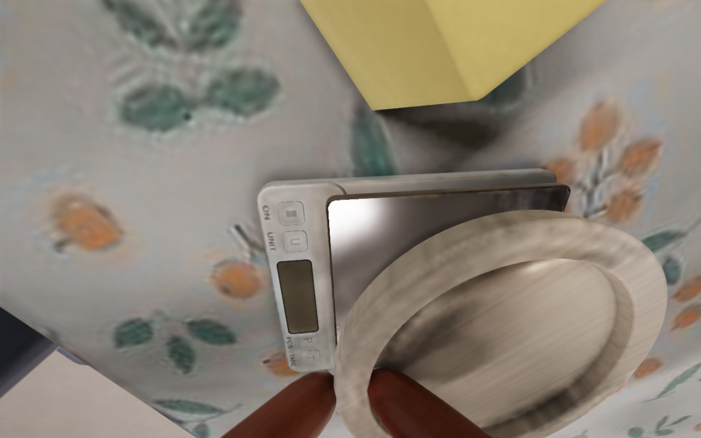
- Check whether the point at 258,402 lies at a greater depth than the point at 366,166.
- yes
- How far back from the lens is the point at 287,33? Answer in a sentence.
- From the look of it, the point at 287,33 is 3.1 inches from the camera.
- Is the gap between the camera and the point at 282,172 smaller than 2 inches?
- no
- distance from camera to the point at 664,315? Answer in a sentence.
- From the viewpoint of this photo, the point at 664,315 is 2.8 inches away.
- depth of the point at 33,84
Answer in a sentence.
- The distance between the lens and the point at 33,84 is 3.1 inches.
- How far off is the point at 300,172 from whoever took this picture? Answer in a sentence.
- Along the camera's viewing axis, the point at 300,172 is 3.9 inches out.
